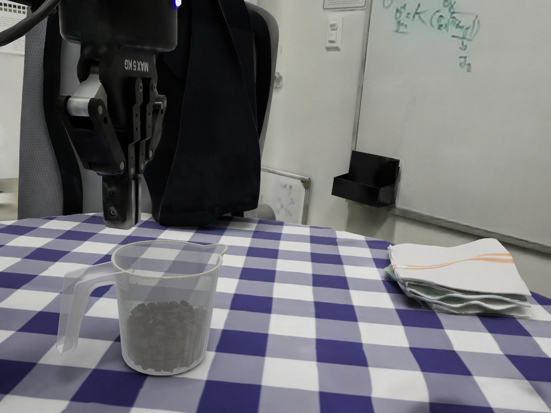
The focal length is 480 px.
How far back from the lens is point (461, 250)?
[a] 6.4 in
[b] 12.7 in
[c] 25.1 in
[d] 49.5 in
[c] 25.1 in
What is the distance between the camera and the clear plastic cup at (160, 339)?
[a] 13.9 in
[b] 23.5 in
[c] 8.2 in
[a] 13.9 in
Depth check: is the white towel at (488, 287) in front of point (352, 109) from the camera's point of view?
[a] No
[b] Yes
[b] Yes
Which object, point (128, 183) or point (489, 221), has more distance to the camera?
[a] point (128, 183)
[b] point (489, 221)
[b] point (489, 221)
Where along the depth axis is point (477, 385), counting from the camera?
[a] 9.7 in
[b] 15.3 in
[b] 15.3 in
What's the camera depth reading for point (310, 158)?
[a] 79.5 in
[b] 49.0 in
[a] 79.5 in
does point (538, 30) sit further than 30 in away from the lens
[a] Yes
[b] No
[a] Yes
